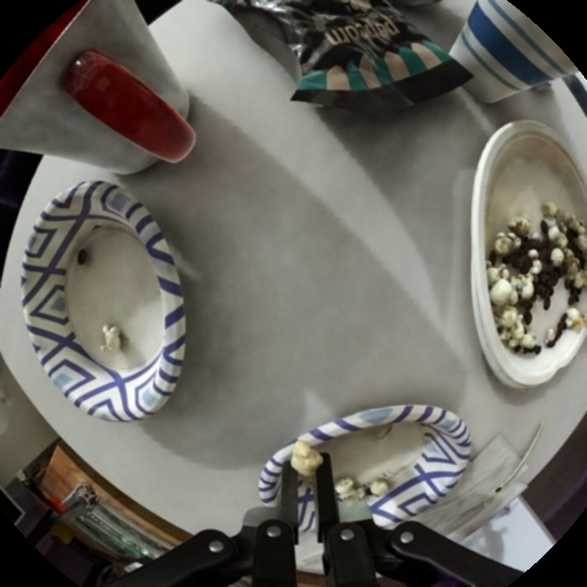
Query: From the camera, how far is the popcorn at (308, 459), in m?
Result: roughly 0.084 metres
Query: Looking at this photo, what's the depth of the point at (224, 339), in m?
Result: roughly 0.144 metres
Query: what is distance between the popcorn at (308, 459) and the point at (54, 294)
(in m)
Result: roughly 0.205 metres
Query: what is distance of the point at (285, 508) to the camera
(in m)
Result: roughly 0.065 metres
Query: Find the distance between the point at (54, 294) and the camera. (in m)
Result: roughly 0.129 metres
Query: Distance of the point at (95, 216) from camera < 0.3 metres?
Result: yes
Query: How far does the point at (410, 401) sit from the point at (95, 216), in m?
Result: roughly 0.243 metres
